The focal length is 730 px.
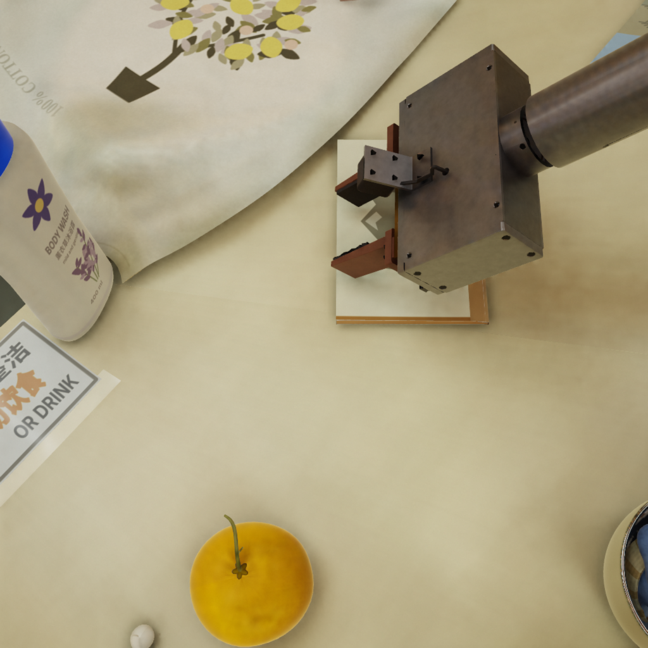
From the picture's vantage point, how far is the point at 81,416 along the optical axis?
0.55 meters

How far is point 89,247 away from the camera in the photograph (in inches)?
20.94

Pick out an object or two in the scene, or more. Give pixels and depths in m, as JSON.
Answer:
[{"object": "white wired headphones", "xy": [140, 633], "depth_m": 0.473}, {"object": "orange", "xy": [233, 598], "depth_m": 0.434}]

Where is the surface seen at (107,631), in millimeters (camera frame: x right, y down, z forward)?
(-144, 205, 486)

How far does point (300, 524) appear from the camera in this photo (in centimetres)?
51.0

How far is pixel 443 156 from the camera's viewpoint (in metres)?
0.48

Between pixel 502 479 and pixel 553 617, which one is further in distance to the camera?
pixel 502 479

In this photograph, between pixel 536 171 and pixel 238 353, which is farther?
pixel 238 353

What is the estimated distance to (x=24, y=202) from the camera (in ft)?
1.44

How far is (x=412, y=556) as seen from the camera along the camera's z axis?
500 millimetres

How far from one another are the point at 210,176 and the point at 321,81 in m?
0.15

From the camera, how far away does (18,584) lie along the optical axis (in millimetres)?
500

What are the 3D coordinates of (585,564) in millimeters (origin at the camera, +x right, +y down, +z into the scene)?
(177, 163, 495)

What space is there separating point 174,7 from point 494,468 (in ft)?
1.71

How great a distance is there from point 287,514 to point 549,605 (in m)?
0.18

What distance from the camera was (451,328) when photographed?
567 millimetres

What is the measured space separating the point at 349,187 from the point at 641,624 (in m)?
0.35
